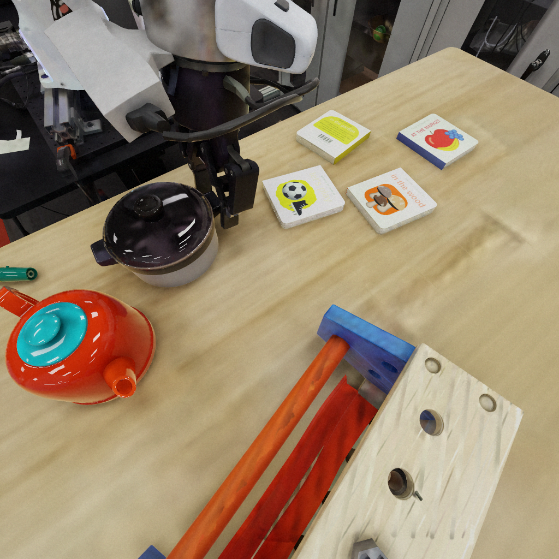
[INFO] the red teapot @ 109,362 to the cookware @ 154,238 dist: 5.1 in
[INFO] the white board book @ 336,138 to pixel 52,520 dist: 23.2 in
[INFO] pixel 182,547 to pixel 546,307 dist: 17.6 in
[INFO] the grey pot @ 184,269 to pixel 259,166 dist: 9.2 in
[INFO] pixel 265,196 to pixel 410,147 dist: 10.8 in
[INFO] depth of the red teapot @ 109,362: 9.3 in
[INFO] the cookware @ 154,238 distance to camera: 11.3 in
